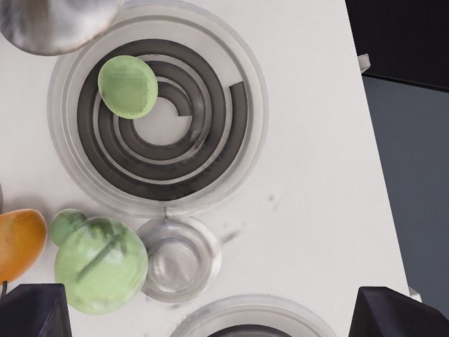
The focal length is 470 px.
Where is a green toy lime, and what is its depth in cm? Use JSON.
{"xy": [119, 83], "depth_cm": 22.9}
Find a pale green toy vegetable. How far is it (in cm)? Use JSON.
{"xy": [90, 266], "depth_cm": 24.5}
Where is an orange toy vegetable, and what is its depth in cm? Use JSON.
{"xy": [2, 254], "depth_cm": 24.7}
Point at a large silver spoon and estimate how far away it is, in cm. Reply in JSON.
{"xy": [60, 11], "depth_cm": 10.4}
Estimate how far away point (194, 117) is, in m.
0.264
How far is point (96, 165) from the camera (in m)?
0.272
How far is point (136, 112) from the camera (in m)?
0.234
